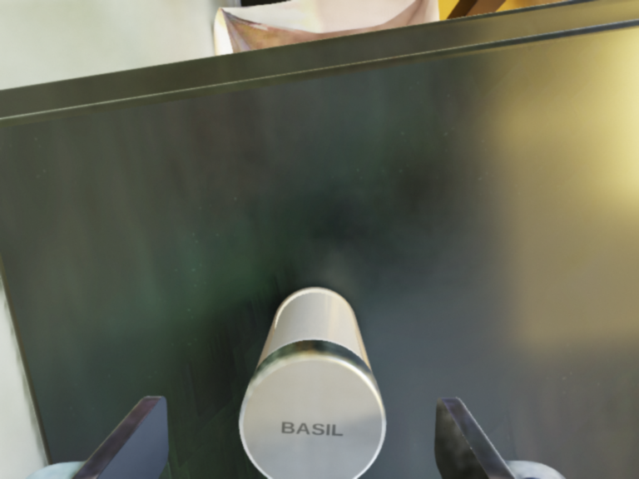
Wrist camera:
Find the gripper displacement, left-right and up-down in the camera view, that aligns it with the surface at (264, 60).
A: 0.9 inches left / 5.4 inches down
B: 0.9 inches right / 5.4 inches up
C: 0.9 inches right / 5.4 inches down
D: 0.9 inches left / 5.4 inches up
D
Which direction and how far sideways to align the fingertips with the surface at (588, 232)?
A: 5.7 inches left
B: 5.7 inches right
B
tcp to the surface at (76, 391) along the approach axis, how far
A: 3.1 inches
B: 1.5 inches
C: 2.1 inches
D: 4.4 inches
A
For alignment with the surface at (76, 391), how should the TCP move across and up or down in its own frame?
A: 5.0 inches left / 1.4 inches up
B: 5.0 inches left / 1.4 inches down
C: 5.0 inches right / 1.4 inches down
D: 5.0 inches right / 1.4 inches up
B
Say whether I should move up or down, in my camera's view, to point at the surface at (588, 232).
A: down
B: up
B
